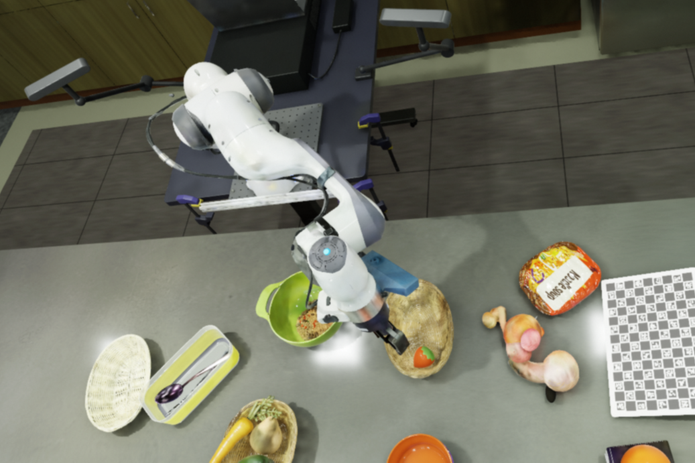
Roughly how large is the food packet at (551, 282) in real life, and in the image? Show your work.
Real size ≈ 16.8 cm
Edge pixels: (529, 299), (587, 256)
Size in pixels = √((587 − 529)² + (299 − 256)²) = 72 px
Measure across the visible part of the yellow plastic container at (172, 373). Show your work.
Real size ≈ 12.7 cm
Edge pixels: (169, 359), (207, 396)
Size in pixels = √((207 − 169)² + (396 − 359)²) = 53 px
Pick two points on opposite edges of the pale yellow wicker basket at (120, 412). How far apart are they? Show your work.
Real size ≈ 23.6 cm
Edge pixels: (104, 431), (132, 334)
Size in pixels = √((132 − 104)² + (431 − 334)²) = 101 px
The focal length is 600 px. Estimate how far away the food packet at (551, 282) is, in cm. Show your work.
Distance from the camera = focal length × real size / size in pixels = 600 × 16.8 / 72 = 140.0 cm
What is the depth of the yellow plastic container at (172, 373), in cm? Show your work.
Distance from the camera = focal length × real size / size in pixels = 600 × 12.7 / 53 = 143.8 cm
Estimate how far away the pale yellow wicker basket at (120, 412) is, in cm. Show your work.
Distance from the camera = focal length × real size / size in pixels = 600 × 23.6 / 101 = 140.2 cm
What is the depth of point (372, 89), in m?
2.025
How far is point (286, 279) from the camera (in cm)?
147.3
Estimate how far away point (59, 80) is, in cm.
159.6
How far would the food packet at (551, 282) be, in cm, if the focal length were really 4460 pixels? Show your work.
Distance from the camera = focal length × real size / size in pixels = 4460 × 16.8 / 72 = 1040.7 cm
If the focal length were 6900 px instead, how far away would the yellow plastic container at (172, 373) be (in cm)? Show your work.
Distance from the camera = focal length × real size / size in pixels = 6900 × 12.7 / 53 = 1653.4 cm
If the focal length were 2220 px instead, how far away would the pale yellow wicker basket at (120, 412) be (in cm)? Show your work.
Distance from the camera = focal length × real size / size in pixels = 2220 × 23.6 / 101 = 518.7 cm
